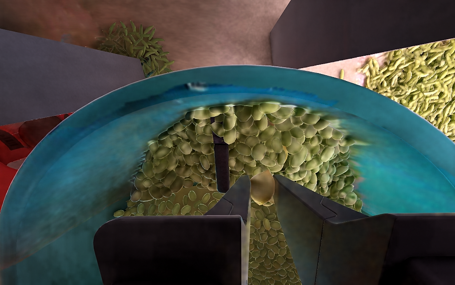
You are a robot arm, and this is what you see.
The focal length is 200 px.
### What direction, left or right, puts the gripper in line with the small dark flat bar?
left

### Distance the end effector must still advance to draw level with the small dark flat bar, in cm? No need to be exact.
7 centimetres

